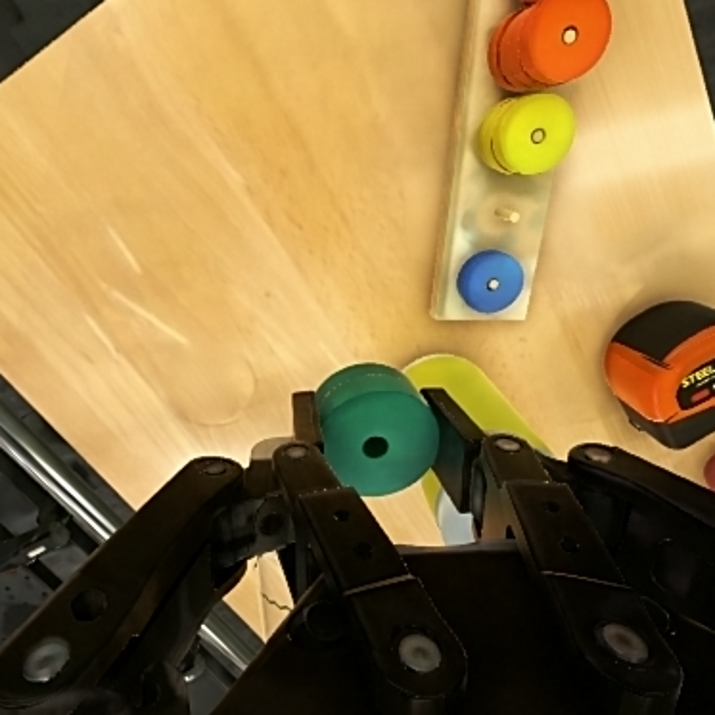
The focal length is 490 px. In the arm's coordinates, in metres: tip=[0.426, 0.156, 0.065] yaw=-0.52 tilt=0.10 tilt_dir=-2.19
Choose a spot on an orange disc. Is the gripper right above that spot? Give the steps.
Orange disc: pixel (547, 54)
Spot straight below the gripper: (320, 286)
Offset right in the image ≈ 0.095 m
Offset up in the image ≈ 0.120 m
Image right, in the arm's axes = (cos(yaw), sin(yaw)) = (cos(-0.52), sin(-0.52)) = (0.868, -0.497)
Image up, in the arm's axes = (-sin(yaw), cos(yaw)) = (0.497, 0.868)
Move = offset right × image right + offset up × image up = 0.095 × (0.868, -0.497) + 0.120 × (0.497, 0.868) = (0.142, 0.057) m
New position = tip + move = (0.426, 0.156) + (0.142, 0.057) = (0.568, 0.213) m
Distance to move = √(0.142² + 0.057²) = 0.153 m
Lined up (within 0.02 m)? 0.153 ≥ 0.02, so no
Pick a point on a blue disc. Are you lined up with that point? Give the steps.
Blue disc: pixel (482, 294)
Spot straight below the gripper: (320, 286)
Offset right in the image ≈ 0.095 m
Offset up in the image ≈ -0.001 m
Image right, in the arm's axes = (cos(yaw), sin(yaw)) = (cos(-0.52), sin(-0.52)) = (0.868, -0.497)
Image up, in the arm's axes = (-sin(yaw), cos(yaw)) = (0.497, 0.868)
Move = offset right × image right + offset up × image up = 0.095 × (0.868, -0.497) + (-0.001) × (0.497, 0.868) = (0.082, -0.048) m
New position = tip + move = (0.426, 0.156) + (0.082, -0.048) = (0.508, 0.108) m
Distance to move = √(0.082² + (-0.048)²) = 0.095 m
Lined up (within 0.02 m)? 0.095 ≥ 0.02, so no
